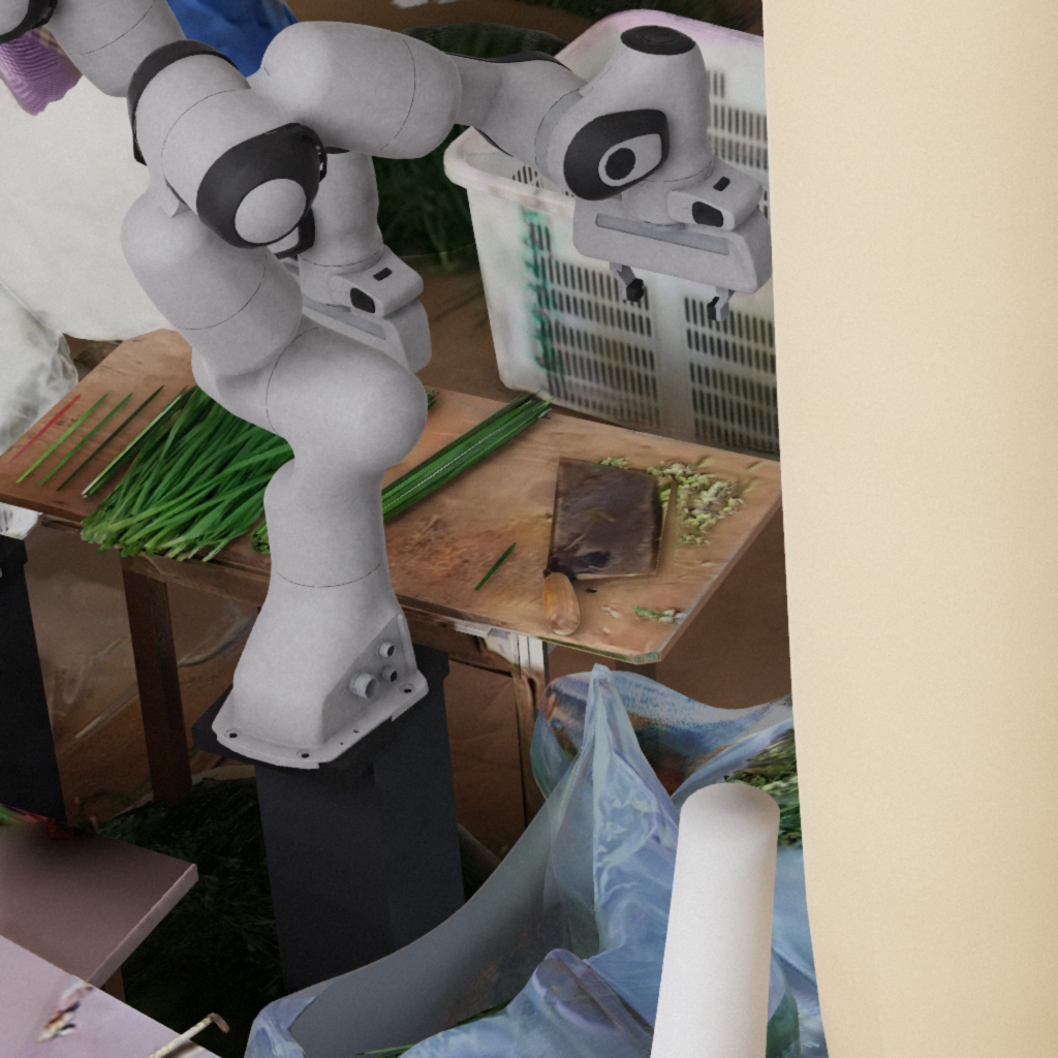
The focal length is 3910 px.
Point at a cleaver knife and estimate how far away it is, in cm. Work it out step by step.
Location: (611, 529)
Edge pixels: (549, 542), (657, 562)
Apparent size = sqrt((657 - 549)^2 + (562 - 542)^2) = 110 px
Physical size: about 11.5 cm
Distance = focal length * physical size / apparent size = 3910 * 11.5 / 110 = 408.8 cm
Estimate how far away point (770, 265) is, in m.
3.688
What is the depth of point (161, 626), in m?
4.211
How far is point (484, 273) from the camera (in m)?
5.054
